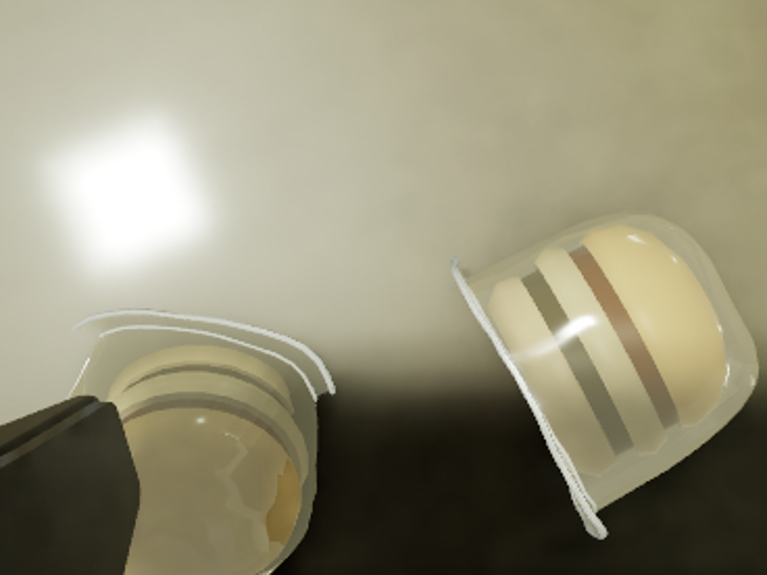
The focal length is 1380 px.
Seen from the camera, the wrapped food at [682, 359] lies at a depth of 16.3 cm.
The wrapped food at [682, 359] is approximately 2.8 cm in width.
